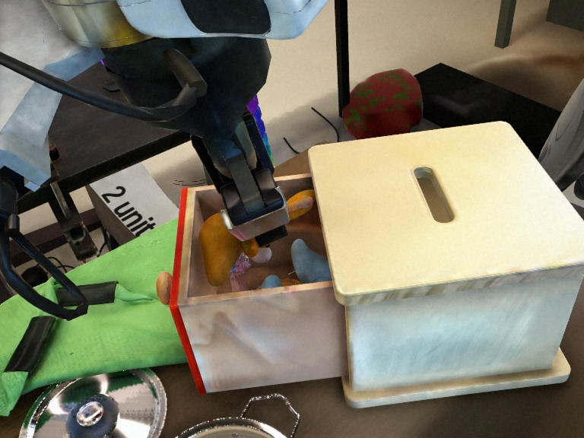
- Which is farther from the spot the photo was taken from, pixel <195, 166> or pixel <209, 401>?
- pixel <195, 166>
- What's the z-distance of the orange plush toy @ <218, 261> from the camera, in inches?
- 14.0 in
- how far away is pixel <276, 414> from the camera in this shot
Report lengths in inches.
- 14.5 in
- What's the camera depth reading for pixel <160, 304>, in inches?
- 17.4 in
- Does pixel <48, 170> appear closer to the camera than pixel <582, 265> in this picture? Answer yes or no.
- yes
- Estimate how far from the lens pixel <561, 327> is. Report lengths in inches.
- 13.3 in
- I'd like to know the distance between pixel <195, 166> and pixel <276, 414>. Report lengths in inches.
- 59.6 in
